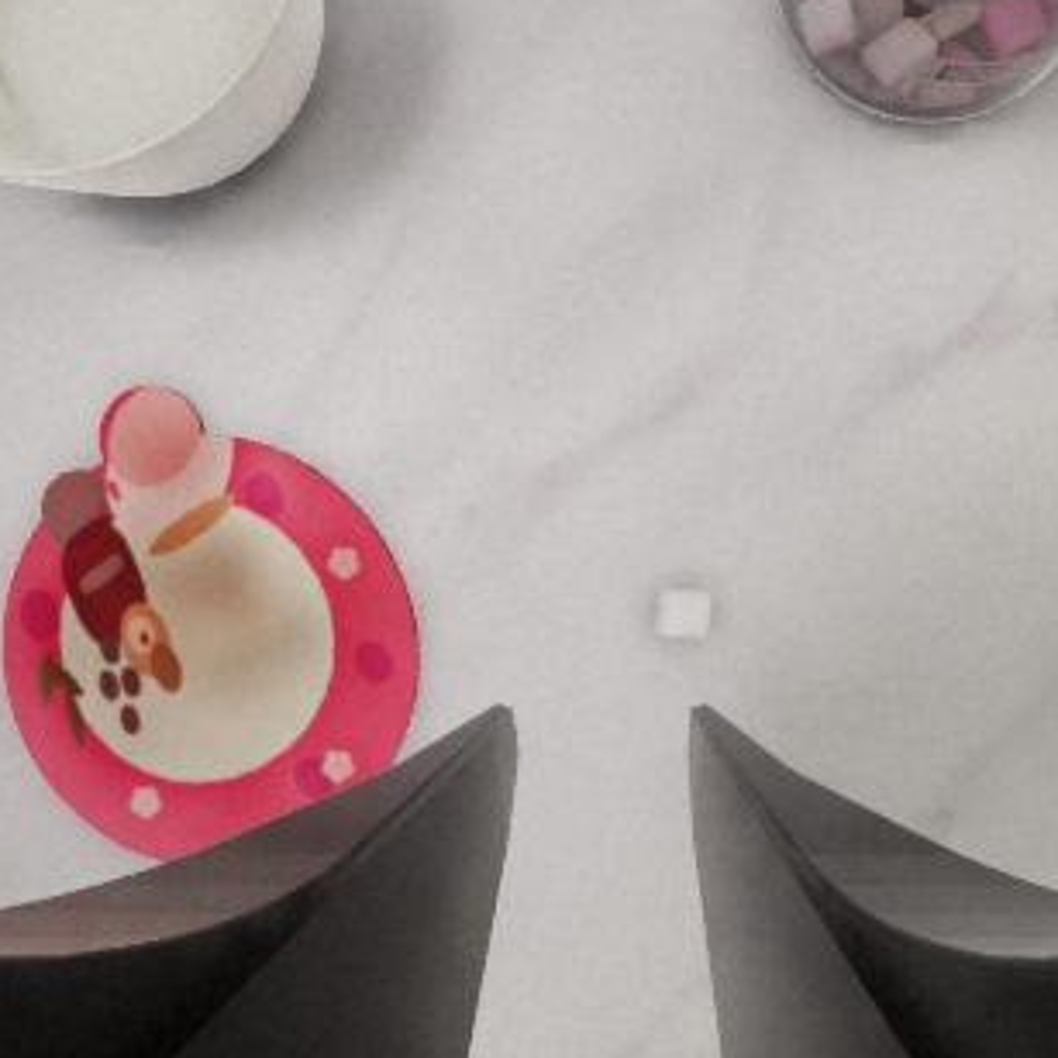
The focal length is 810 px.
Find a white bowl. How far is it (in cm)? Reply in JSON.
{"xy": [136, 32], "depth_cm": 21.4}
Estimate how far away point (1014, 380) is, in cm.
21.7
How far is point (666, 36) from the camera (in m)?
0.22
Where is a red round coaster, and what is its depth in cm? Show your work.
Location: (160, 694)
Edge pixels: (103, 837), (306, 464)
Apparent size = sqrt((306 - 103)^2 + (837 - 464)^2) = 425 px
Real size: about 11.4 cm
Distance = focal length * real size / apparent size = 810 * 11.4 / 425 = 21.7 cm
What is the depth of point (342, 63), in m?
0.22
